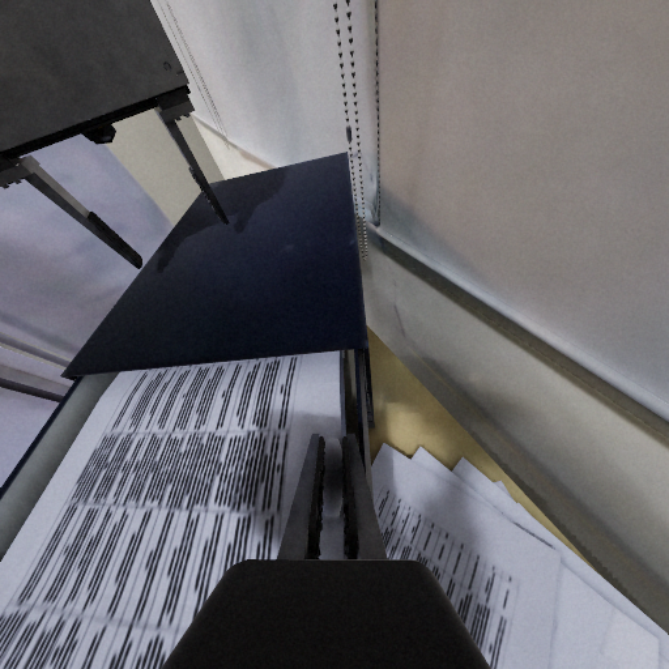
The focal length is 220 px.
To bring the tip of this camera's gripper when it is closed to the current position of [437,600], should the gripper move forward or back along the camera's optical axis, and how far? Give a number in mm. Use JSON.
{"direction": "back", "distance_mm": 96}

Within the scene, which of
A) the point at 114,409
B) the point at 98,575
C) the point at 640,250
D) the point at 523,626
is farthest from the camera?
the point at 523,626

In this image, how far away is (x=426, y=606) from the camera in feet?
0.061

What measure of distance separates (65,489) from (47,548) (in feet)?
0.105

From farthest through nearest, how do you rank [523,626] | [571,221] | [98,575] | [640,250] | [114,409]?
[523,626] → [114,409] → [571,221] → [640,250] → [98,575]

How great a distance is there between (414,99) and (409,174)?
6.2cm

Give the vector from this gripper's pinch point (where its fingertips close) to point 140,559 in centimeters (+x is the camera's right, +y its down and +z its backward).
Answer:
(-10.8, 6.2, -0.8)

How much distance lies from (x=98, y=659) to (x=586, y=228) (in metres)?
0.376

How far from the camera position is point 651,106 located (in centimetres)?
11.5

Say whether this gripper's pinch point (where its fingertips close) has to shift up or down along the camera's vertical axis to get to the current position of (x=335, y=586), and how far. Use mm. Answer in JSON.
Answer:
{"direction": "up", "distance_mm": 40}

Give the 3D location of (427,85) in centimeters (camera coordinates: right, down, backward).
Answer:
(8.3, -22.1, -19.6)

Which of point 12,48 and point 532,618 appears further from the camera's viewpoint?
point 532,618

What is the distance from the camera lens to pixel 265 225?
27.7 centimetres

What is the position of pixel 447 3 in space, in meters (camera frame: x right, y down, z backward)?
(0.081, -0.237, -0.158)

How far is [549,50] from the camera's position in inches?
5.20

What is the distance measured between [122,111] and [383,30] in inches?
9.29

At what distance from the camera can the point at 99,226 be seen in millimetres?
200

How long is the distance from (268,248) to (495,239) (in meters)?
0.235

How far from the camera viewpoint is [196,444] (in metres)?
0.154

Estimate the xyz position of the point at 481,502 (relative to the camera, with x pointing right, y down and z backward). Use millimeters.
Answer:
(189, 215, -283)

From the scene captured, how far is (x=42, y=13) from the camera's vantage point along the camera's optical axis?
0.126 meters

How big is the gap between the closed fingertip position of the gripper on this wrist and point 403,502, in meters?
0.259

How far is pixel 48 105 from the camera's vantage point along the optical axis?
0.474 ft

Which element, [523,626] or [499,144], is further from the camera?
[523,626]

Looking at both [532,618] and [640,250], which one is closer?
[640,250]

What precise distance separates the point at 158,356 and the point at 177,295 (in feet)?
0.241

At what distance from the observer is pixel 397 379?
400mm
